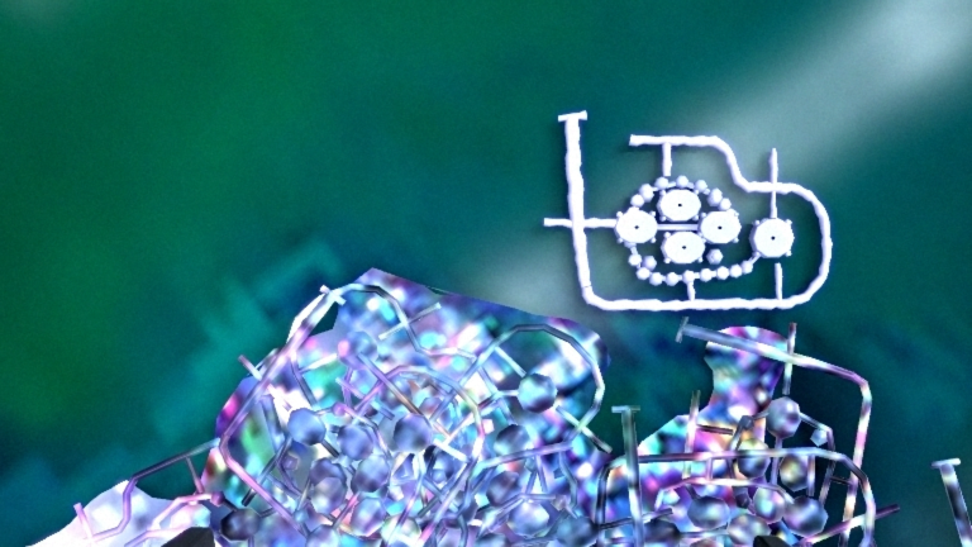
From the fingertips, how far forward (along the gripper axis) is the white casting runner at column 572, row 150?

6.8 centimeters.

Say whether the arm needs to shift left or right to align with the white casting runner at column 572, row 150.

Right.

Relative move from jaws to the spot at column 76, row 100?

Left by 8.3 centimeters / up by 4.9 centimeters / forward by 7.5 centimeters.

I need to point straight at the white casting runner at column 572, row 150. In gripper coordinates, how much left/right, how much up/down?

Right by 1.7 centimeters / up by 4.1 centimeters.

